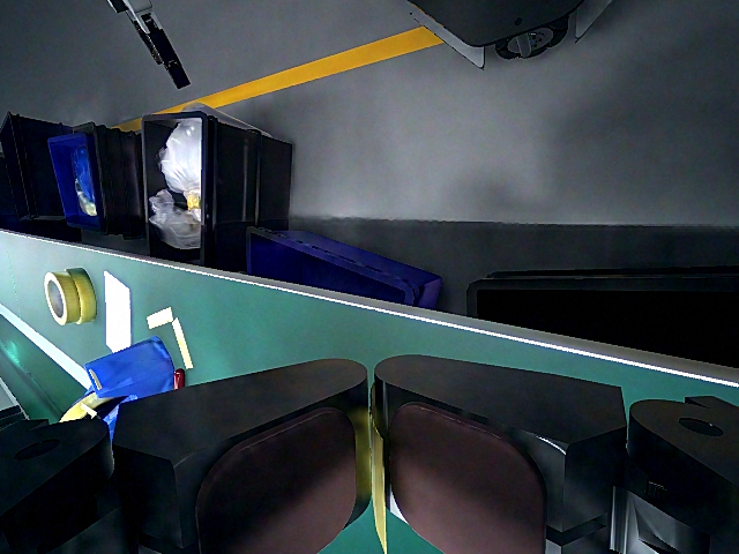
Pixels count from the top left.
Looking at this photo, what's the depth of the white paper sheet seen at 120,315? (Unit: centimeters) No need to be exact.
Answer: 54
Please tell me the depth of the tape roll seen at 64,284 as seen from the camera. (Unit: centimeters) No need to be exact.
Answer: 57
What's the distance from my viewpoint to the spot at pixel 204,188? (Unit: centimeters) No need to be exact.
Answer: 98
Please determine how far apart the spot at pixel 313,362 and the white paper sheet seen at 120,315 are. (Unit: centimeters) No need to be exact.
Answer: 62
